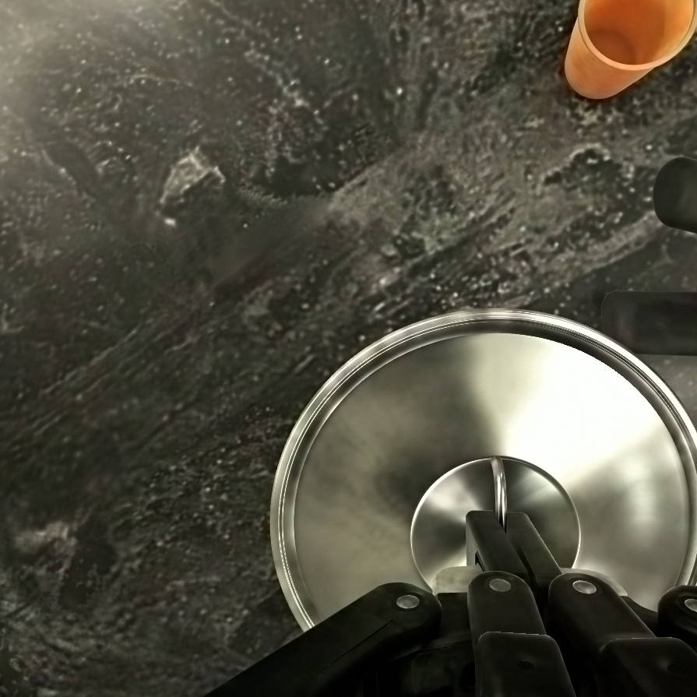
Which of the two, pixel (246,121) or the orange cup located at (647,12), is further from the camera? pixel (246,121)
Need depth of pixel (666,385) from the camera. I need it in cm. 16.0
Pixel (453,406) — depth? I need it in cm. 16.1
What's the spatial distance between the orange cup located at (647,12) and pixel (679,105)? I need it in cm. 4.4
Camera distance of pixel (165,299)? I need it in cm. 30.9
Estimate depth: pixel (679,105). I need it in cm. 27.1
